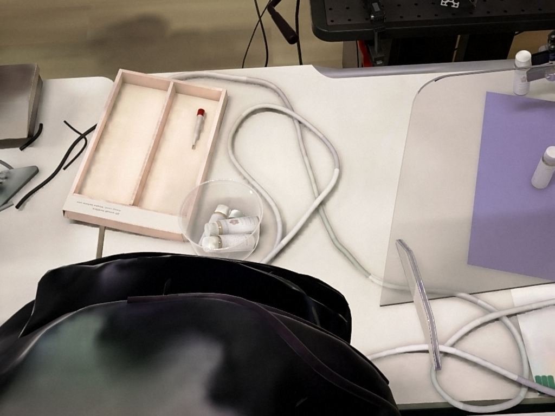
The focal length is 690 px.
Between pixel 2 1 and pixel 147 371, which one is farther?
pixel 2 1

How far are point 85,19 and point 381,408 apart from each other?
2114 mm

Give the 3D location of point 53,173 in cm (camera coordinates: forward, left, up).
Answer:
(107.6, 34.7, 5.3)

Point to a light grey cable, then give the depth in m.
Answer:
[505, 321], 0.908 m

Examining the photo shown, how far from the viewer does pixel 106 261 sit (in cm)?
58.1

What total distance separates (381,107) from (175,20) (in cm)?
136.7

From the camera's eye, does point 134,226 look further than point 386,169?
No

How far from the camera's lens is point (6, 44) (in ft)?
7.483

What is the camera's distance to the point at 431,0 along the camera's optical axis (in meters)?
1.213

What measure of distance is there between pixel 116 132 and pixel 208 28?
127.8cm

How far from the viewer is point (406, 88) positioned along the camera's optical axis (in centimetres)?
114.8

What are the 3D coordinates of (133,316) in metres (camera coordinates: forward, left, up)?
(0.446, 0.093, -0.070)

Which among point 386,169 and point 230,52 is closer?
point 386,169

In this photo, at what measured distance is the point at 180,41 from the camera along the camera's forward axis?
225.4 cm

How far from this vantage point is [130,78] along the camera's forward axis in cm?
113.6

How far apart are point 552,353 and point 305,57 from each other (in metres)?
1.489

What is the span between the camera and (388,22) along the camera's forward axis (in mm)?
1189

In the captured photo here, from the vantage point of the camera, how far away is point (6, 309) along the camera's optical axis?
95.9 cm

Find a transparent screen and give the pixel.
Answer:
(456,180)

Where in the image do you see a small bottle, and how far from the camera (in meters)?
(241, 222), 0.968 meters
